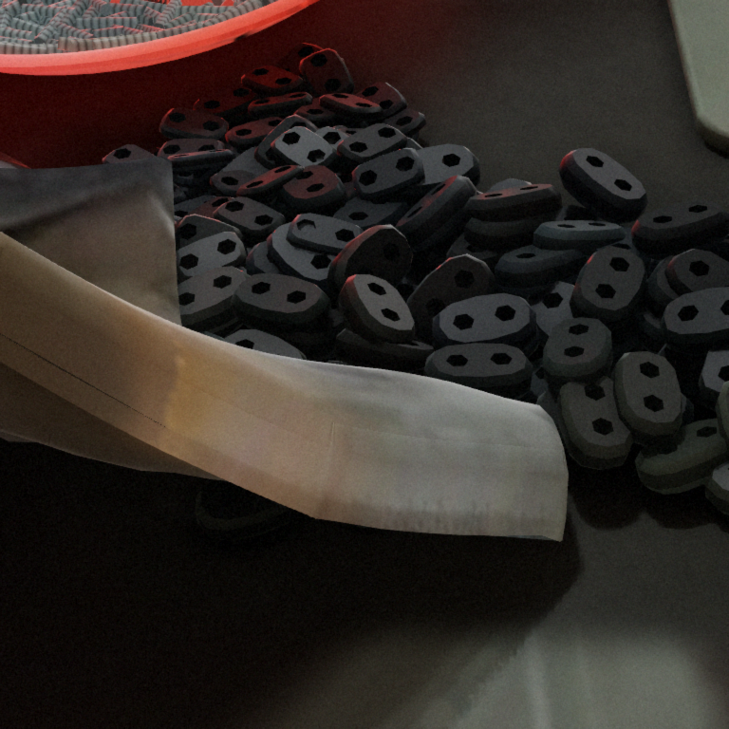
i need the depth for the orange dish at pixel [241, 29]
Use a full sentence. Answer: In camera coordinates, the orange dish at pixel [241, 29] has a depth of 50.7 cm.
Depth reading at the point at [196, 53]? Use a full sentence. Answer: Looking through the camera, the point at [196, 53] is about 52.9 cm away.
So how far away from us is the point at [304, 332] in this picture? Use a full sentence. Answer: The range from the camera to the point at [304, 332] is 43.0 cm.
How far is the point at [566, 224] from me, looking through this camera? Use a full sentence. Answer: Seen from the camera, the point at [566, 224] lies at a depth of 44.9 cm.
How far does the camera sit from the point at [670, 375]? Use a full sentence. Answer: The camera is separated from the point at [670, 375] by 41.1 cm.
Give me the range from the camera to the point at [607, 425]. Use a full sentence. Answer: The z-distance from the camera to the point at [607, 425] is 40.5 cm.
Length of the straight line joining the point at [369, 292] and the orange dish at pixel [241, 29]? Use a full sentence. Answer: The Euclidean distance from the point at [369, 292] to the orange dish at pixel [241, 29] measures 10.8 cm.
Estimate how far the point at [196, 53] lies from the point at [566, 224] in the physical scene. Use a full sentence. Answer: Taking depth into account, the point at [566, 224] and the point at [196, 53] are 12.9 cm apart.
